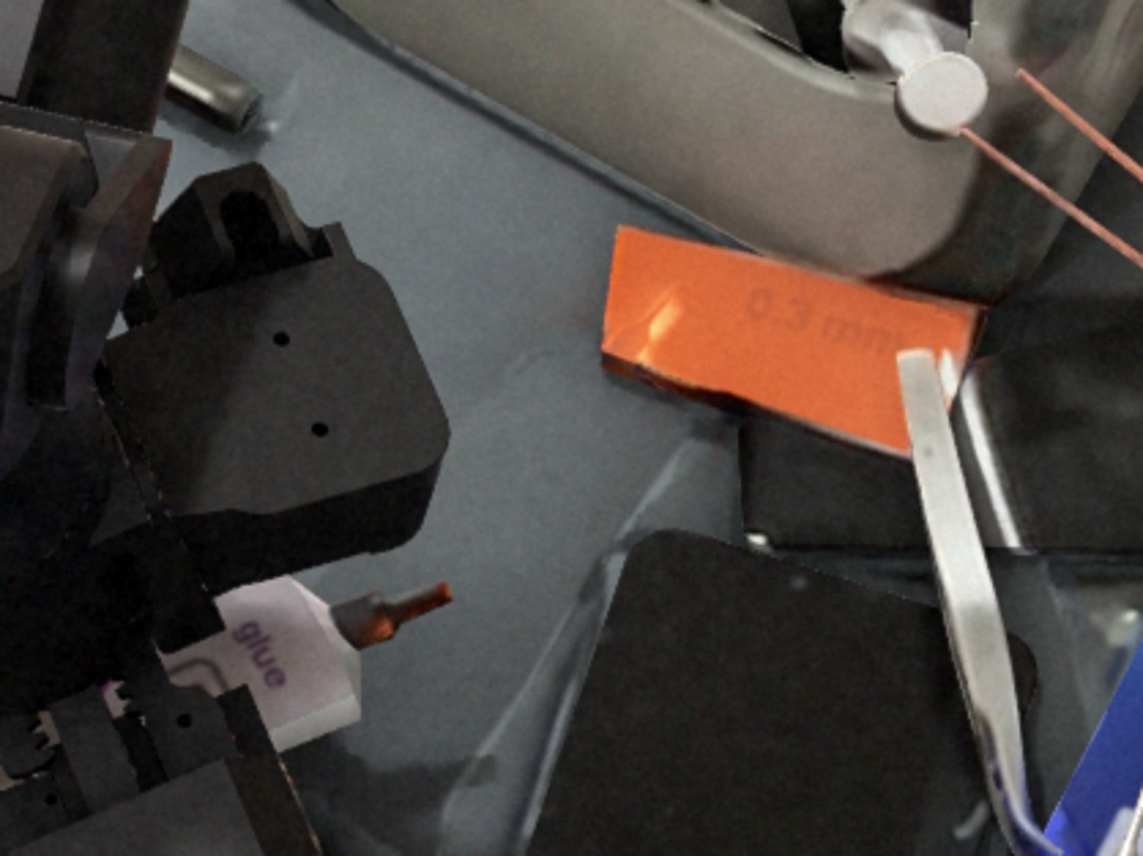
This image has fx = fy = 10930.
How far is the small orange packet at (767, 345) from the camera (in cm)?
220.4
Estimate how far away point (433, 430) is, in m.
2.037
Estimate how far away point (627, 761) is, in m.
2.176
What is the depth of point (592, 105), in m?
2.225
